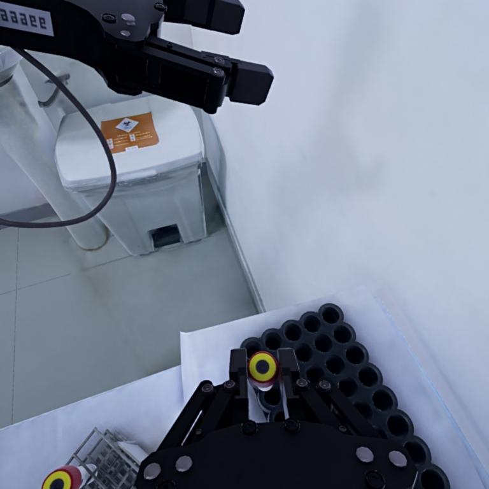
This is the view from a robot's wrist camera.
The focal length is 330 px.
Say whether I should move up or down, in my camera's view, to point at the grey wire rack @ <140, 454>.
Answer:
Down
what sideways move puts the gripper in line with the grey wire rack @ <140, 454>?
Answer:
Left by 8.1cm
By how much should the gripper move forward to bring its tips level with the grey wire rack @ <140, 454>?
Answer:
1.9cm
